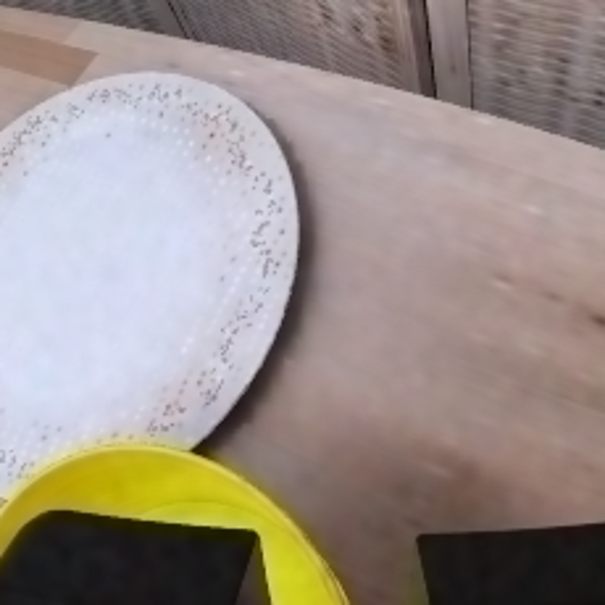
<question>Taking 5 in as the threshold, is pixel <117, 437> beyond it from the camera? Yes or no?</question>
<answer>yes</answer>
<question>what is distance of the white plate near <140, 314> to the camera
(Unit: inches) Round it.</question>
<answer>12 in, roughly.</answer>
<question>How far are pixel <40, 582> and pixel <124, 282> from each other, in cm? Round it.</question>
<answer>Close to 29 cm.</answer>
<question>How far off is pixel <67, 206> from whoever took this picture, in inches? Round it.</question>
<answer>About 14 in.</answer>
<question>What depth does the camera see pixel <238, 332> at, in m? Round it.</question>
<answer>0.28 m or so.</answer>
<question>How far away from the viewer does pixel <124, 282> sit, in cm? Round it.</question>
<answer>Estimated at 32 cm.</answer>
